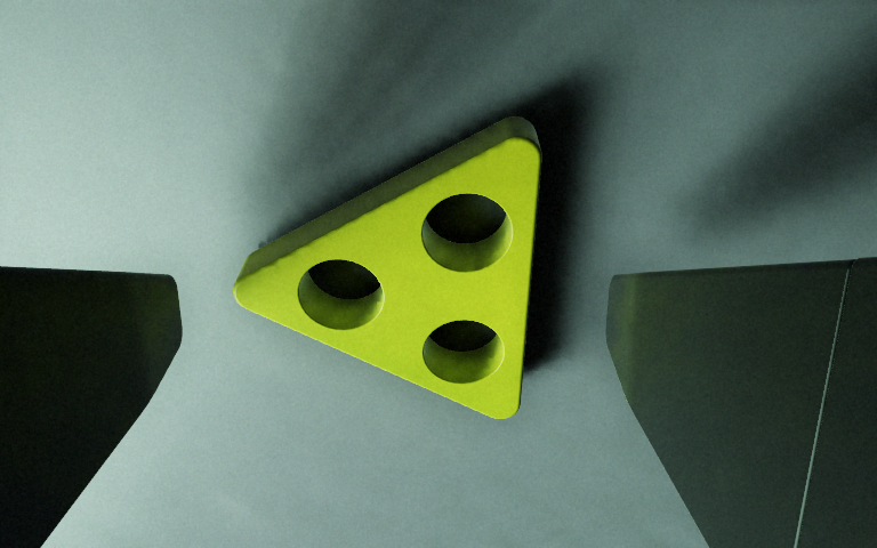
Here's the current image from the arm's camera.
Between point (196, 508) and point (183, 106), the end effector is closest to point (183, 106).
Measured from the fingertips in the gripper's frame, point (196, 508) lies 4.4 cm left, 5.7 cm down and 2.7 cm forward.
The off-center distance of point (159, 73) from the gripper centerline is 3.2 cm left.
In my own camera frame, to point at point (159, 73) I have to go up.
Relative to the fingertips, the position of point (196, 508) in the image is lower.
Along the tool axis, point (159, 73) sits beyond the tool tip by 0.5 cm.
